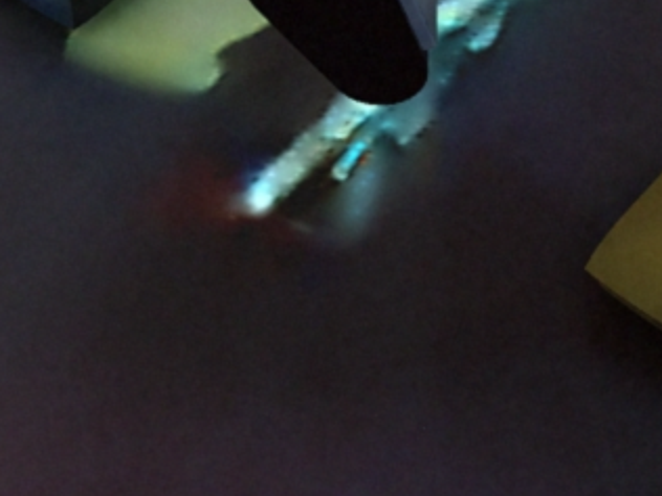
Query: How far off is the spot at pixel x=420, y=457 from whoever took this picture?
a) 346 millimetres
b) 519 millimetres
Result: a
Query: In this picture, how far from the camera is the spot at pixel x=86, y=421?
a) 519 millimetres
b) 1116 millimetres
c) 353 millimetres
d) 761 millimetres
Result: c
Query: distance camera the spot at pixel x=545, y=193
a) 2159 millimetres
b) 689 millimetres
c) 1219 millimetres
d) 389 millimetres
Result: d
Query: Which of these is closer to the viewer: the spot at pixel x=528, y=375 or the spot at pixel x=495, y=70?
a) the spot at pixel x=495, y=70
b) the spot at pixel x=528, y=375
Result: b
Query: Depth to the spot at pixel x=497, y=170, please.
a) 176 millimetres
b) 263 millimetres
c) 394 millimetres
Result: c
